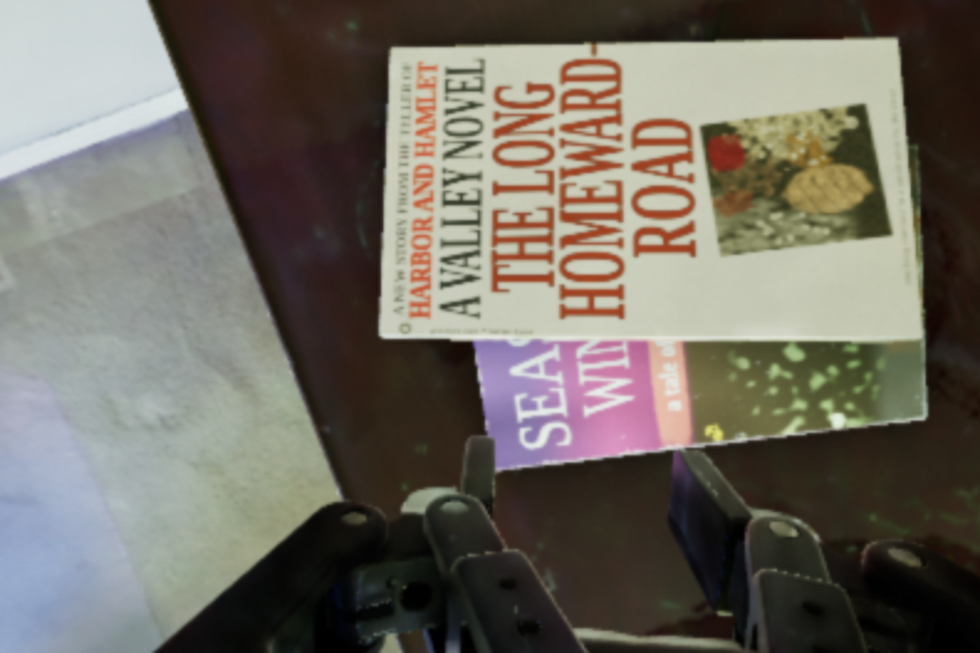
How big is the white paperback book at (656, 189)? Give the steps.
Actual span ≈ 17.7 cm
Endpoints: (386, 189), (910, 189)
Span in pixels = 910 - 386 = 524 px
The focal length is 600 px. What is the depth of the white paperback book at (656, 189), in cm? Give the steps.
Distance = focal length · actual span / span in pixels = 600 · 17.7 / 524 = 20.3 cm
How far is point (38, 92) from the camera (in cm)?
78.0
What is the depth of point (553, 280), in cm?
20.6
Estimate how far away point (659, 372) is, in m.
0.236
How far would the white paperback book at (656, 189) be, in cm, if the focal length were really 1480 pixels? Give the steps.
Distance = focal length · actual span / span in pixels = 1480 · 17.7 / 524 = 50.0 cm
